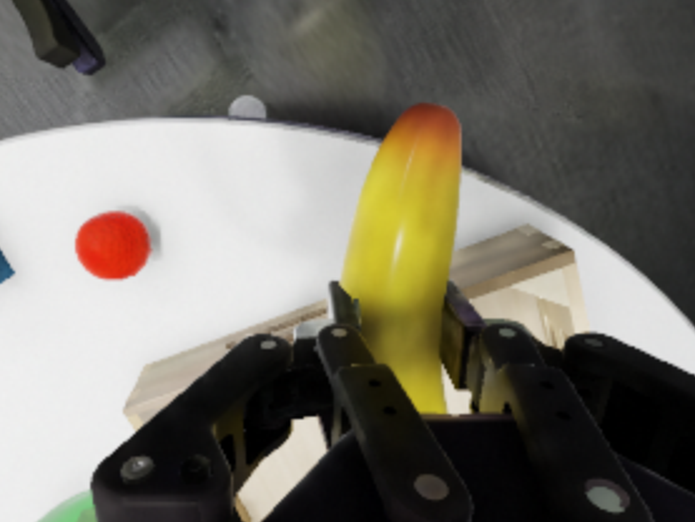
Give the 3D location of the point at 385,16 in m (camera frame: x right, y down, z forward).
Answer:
(0.046, -0.466, 0.951)

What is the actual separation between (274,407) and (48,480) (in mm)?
357

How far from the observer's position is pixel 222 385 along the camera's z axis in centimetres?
9.9

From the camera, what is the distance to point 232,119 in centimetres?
28.0

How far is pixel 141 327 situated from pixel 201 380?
0.807 ft

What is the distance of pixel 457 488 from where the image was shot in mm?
72

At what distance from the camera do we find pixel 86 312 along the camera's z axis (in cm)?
30.5

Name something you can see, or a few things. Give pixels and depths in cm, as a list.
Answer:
- yellow banana [402, 189]: 14.1 cm

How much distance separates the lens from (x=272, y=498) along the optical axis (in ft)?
1.230

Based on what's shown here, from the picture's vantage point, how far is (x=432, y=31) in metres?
0.974

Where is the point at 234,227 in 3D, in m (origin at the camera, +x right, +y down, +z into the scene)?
(-0.080, -0.021, 0.300)

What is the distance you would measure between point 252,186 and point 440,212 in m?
0.178

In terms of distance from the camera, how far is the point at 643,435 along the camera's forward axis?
12.3 cm

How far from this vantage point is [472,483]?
82mm
